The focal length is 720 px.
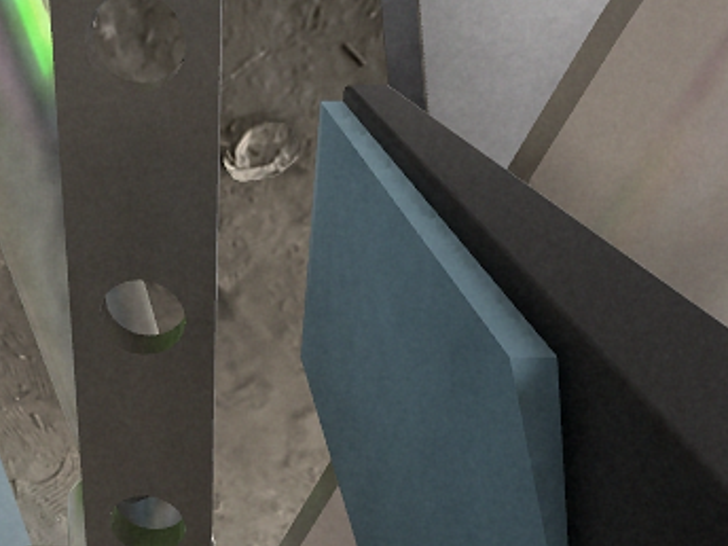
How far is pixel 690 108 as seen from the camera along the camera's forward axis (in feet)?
0.235

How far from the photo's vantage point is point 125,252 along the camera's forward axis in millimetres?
86

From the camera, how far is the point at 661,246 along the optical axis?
0.260 ft

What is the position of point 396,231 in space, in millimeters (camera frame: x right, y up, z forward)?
(1, 3, 47)

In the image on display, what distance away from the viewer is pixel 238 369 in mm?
1059

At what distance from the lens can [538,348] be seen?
35 millimetres

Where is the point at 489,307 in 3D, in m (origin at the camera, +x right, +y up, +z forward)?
(0.005, -0.001, 0.037)

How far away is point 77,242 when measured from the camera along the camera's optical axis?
0.084 m

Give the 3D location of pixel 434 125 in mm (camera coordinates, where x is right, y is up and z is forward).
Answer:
(4, 12, 58)

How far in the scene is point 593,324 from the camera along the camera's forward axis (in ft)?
0.115

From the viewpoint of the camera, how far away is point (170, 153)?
8.1 cm

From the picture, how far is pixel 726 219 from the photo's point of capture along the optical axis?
78mm
